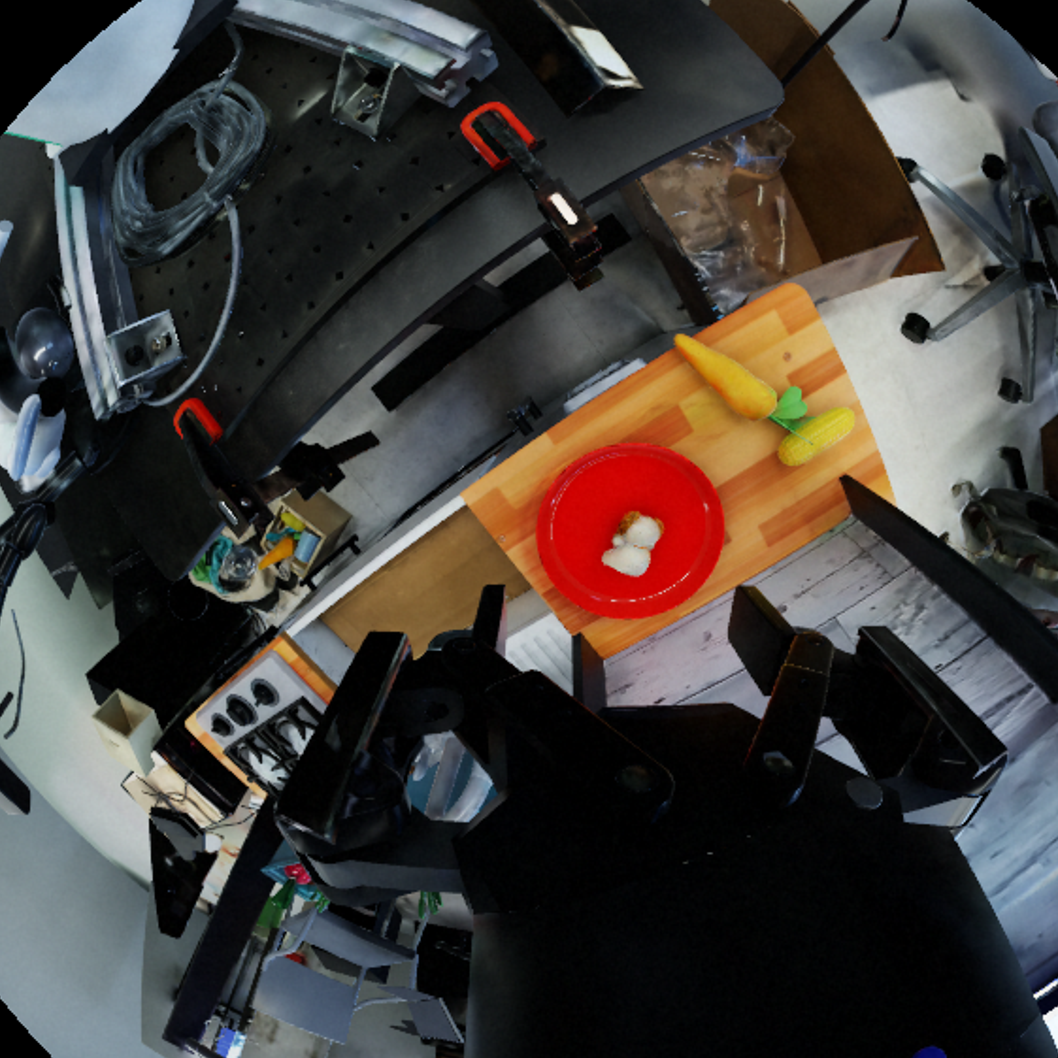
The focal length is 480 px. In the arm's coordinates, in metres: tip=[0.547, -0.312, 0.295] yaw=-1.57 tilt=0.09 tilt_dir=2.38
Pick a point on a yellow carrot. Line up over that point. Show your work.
Yellow carrot: at (715, 374)
Where the gripper would land: (594, 442)
Error right in the image ~ 0.101 m
Error up in the image ~ 0.074 m
Image right, in the arm's axes = (cos(yaw), sin(yaw)) = (cos(-1.57), sin(-1.57)) = (0.001, -1.000)
Image up, in the arm's axes = (-sin(yaw), cos(yaw)) = (1.000, 0.001)
Move = error right * image right + error up * image up = 0.101 * (0.001, -1.000) + 0.074 * (1.000, 0.001) = (0.074, -0.101) m
Goal = tip + move = (0.547, -0.312) + (0.074, -0.101) = (0.621, -0.413) m
Distance to move = sqrt(0.074**2 + (-0.101)**2) = 0.125 m
Lined up to begin with (within 0.02 m)? 0.125 >= 0.02, so no
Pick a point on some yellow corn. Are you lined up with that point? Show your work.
Yellow corn: at (830, 429)
Where the gripper would land: (594, 442)
Error right in the image ~ 0.220 m
Error up in the image ~ 0.040 m
Image right, in the arm's axes = (cos(yaw), sin(yaw)) = (cos(-1.57), sin(-1.57)) = (0.001, -1.000)
Image up, in the arm's axes = (-sin(yaw), cos(yaw)) = (1.000, 0.001)
Move = error right * image right + error up * image up = 0.220 * (0.001, -1.000) + 0.040 * (1.000, 0.001) = (0.040, -0.220) m
Goal = tip + move = (0.547, -0.312) + (0.040, -0.220) = (0.587, -0.532) m
Distance to move = sqrt(0.040**2 + (-0.220)**2) = 0.224 m
Lined up (within 0.02 m)? 0.224 >= 0.02, so no
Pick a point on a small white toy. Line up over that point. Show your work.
Small white toy: at (638, 547)
Where the gripper would land: (594, 442)
Error right in the image ~ 0.045 m
Error up in the image ~ -0.089 m
Image right, in the arm's axes = (cos(yaw), sin(yaw)) = (cos(-1.57), sin(-1.57)) = (0.001, -1.000)
Image up, in the arm's axes = (-sin(yaw), cos(yaw)) = (1.000, 0.001)
Move = error right * image right + error up * image up = 0.045 * (0.001, -1.000) + (-0.089) * (1.000, 0.001) = (-0.089, -0.045) m
Goal = tip + move = (0.547, -0.312) + (-0.089, -0.045) = (0.458, -0.357) m
Distance to move = sqrt((-0.089)**2 + (-0.045)**2) = 0.100 m
Lined up to begin with (within 0.02 m)? 0.100 >= 0.02, so no
